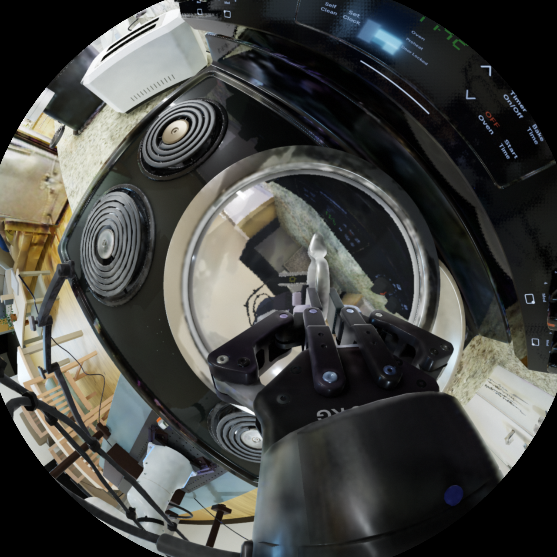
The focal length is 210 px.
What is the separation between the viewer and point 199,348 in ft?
0.663

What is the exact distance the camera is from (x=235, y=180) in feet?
0.638

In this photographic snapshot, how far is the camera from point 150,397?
0.302 meters

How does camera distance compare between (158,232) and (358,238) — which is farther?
(158,232)

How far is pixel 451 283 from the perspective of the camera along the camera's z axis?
0.203 meters

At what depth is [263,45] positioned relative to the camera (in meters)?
0.141

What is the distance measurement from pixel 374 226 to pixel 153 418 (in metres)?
0.715

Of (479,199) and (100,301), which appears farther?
(100,301)

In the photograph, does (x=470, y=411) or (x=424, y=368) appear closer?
(x=424, y=368)

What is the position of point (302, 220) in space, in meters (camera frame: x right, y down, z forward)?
(0.023, -0.056, 0.193)

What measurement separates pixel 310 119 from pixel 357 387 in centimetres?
33.7

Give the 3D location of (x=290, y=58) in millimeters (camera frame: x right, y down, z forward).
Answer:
(15, -294, 165)

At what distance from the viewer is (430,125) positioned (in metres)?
0.101

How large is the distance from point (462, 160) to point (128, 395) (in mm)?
849

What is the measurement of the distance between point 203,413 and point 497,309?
0.508 meters

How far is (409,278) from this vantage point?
0.199 metres

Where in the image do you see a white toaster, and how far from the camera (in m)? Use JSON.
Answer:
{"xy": [182, 69], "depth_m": 0.264}

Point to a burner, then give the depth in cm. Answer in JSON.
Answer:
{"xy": [128, 253], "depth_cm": 27.6}

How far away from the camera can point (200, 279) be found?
0.205 metres
